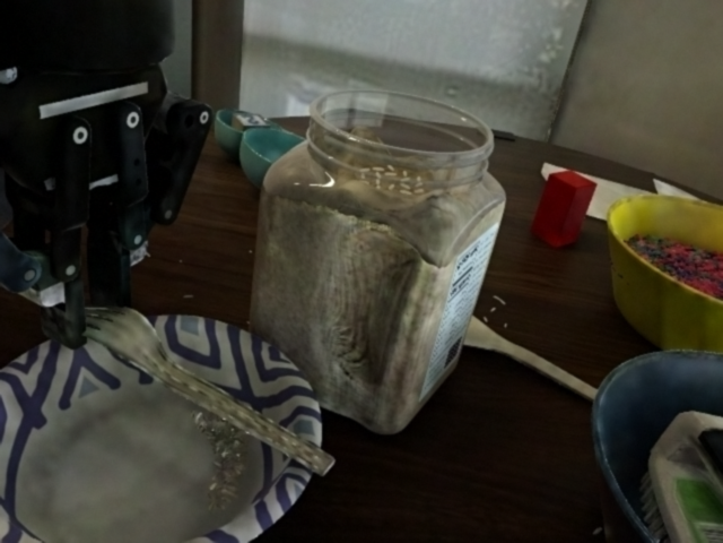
1. Given the red block located at <575, 199> and the yellow bowl located at <654, 300>, return the one farther from the camera.
the red block
2. Given the beige fork located at <138, 333> and the spoon located at <482, 337>, return the one farther from the camera.
the spoon
3. Given the jar located at <441, 201> and pixel <234, 200>, return the one farther from the camera.
pixel <234, 200>
4. Given pixel <482, 308> and pixel <635, 407>, return the one farther from the camera.
pixel <482, 308>
5. Given pixel <400, 535> and pixel <232, 33>, return the one farther from the camera.
pixel <232, 33>
6. Given pixel <79, 34> and pixel <611, 358>, return the one farther from the camera.
pixel <611, 358>
7. What's the as-the-crow-flies distance from the red block located at <575, 199> to pixel <400, 535> in meters?
0.345 metres
8. In three-dimensional space, how far apart are the spoon located at <482, 337> and pixel <232, 33> in meters?
1.790 metres
